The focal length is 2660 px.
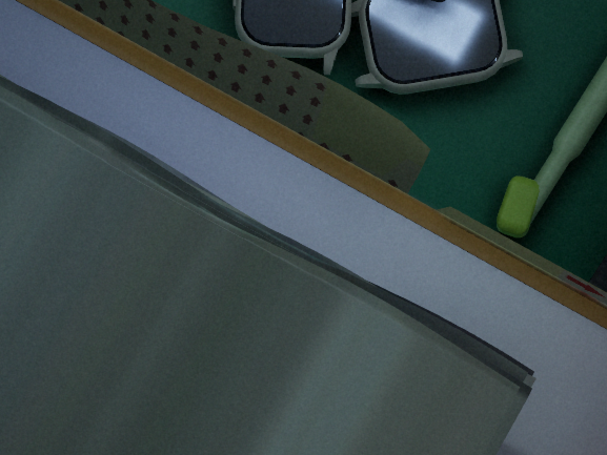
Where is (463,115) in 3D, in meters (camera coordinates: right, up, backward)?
(0.054, 0.038, -0.897)

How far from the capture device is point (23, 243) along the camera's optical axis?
0.544 m

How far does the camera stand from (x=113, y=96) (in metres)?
0.650

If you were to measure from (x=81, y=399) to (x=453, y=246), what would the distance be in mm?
137

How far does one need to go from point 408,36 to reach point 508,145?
0.164 feet

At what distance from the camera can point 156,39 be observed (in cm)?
67.0

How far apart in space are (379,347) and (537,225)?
0.356 meters

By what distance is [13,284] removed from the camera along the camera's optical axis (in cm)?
54.2

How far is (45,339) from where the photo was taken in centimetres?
54.0

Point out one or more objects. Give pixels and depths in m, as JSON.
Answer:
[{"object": "light green pen", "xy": [606, 81], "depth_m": 0.889}]

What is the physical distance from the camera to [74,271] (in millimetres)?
543

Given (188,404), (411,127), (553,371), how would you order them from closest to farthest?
(188,404), (553,371), (411,127)

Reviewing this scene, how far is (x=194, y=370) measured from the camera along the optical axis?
0.539m

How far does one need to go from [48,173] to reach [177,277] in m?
0.034

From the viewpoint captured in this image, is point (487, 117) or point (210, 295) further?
point (487, 117)

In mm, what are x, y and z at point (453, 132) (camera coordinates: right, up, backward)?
(51, 32, -896)

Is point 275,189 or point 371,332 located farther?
point 275,189

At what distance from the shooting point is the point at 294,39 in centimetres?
88.8
